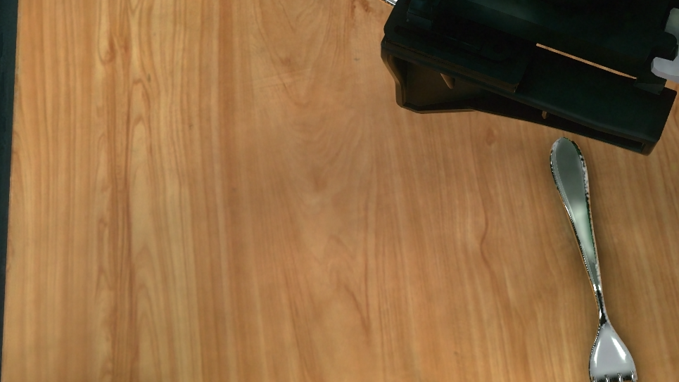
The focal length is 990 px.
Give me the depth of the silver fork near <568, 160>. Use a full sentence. The silver fork near <568, 160> sits 48.9cm from the camera.
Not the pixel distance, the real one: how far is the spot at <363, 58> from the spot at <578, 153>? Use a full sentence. A string stretched from the spot at <363, 58> to the spot at <578, 153> would measure 12.7cm.
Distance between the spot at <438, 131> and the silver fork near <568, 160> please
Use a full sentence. The silver fork near <568, 160> lies at a distance from the spot at <438, 131> of about 6.8cm.
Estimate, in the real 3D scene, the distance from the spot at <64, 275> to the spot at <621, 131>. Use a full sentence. As the crow flies, the spot at <64, 275> to the spot at <621, 131> is 31.0cm.
